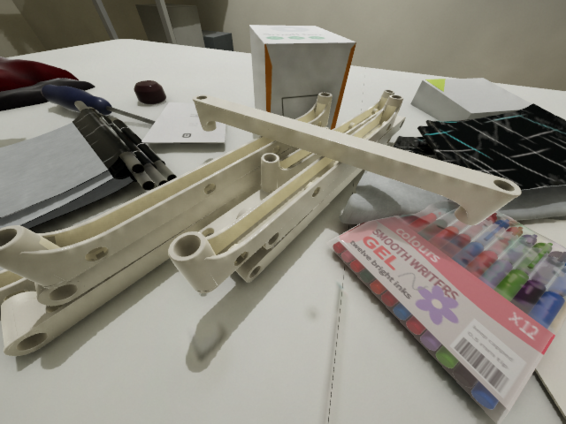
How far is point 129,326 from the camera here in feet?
0.39

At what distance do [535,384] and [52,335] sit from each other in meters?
0.28

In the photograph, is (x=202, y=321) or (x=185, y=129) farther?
(x=185, y=129)

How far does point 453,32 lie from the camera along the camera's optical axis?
119.8cm

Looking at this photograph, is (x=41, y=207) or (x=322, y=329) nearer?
(x=322, y=329)

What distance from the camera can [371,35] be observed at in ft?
4.32

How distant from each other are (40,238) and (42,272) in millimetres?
16

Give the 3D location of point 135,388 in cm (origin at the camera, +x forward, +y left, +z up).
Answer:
(10.0, 7.7, -9.2)

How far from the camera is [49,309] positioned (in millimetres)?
109

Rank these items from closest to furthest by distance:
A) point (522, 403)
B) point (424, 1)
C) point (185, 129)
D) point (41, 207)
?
1. point (522, 403)
2. point (41, 207)
3. point (185, 129)
4. point (424, 1)

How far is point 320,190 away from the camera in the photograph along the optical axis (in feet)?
0.48

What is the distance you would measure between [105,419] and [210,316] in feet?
0.20

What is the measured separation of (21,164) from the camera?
18.2 centimetres

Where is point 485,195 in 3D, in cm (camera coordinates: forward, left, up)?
(11.8, -12.4, 1.0)

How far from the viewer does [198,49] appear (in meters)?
0.65

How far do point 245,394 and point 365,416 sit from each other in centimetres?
6.2

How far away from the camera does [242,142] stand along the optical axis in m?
0.26
